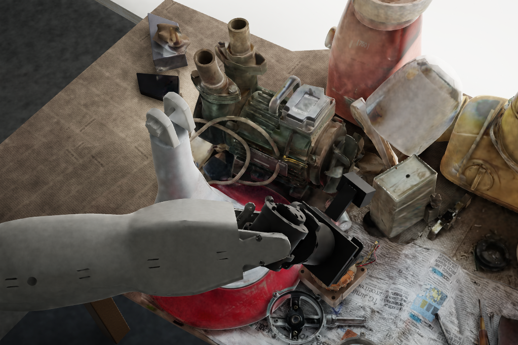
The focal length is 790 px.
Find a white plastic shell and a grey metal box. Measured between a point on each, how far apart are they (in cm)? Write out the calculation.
White plastic shell: at (420, 95), depth ~ 116.2 cm
Grey metal box: at (391, 211), depth ~ 118.6 cm
Gap in the image plane ~ 17.3 cm
Depth gap = 118.6 - 116.2 = 2.4 cm
Straight-line distance = sqrt(gap in the image plane**2 + depth gap**2) = sqrt(17.3**2 + 2.4**2) = 17.5 cm
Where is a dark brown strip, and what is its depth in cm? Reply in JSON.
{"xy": [511, 329], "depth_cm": 115.2}
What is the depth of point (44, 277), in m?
0.85
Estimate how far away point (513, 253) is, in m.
1.23
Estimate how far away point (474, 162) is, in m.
1.23
